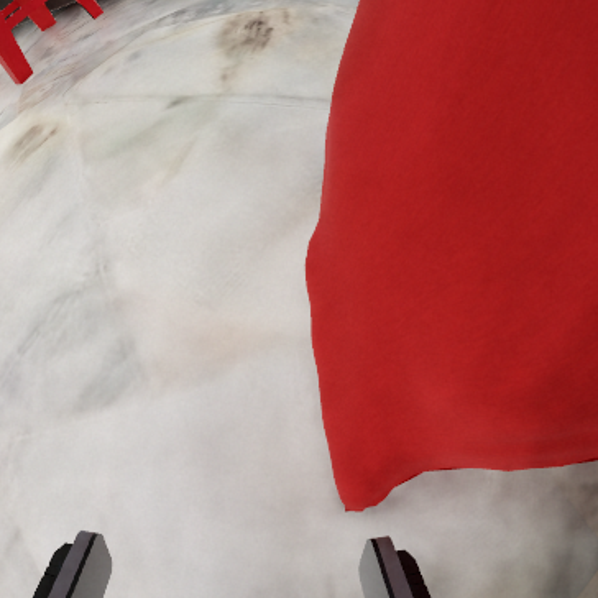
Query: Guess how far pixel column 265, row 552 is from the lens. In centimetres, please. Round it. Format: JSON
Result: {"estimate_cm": 23}
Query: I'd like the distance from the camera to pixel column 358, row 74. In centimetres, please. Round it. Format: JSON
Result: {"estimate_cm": 12}
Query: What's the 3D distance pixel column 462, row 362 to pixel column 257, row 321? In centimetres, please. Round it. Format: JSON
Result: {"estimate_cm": 22}
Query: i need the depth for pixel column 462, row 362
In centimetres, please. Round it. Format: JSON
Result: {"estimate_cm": 9}
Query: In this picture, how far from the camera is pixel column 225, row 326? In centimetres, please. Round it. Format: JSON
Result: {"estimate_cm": 31}
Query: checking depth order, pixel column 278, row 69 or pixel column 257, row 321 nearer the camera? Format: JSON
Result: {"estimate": "pixel column 257, row 321"}
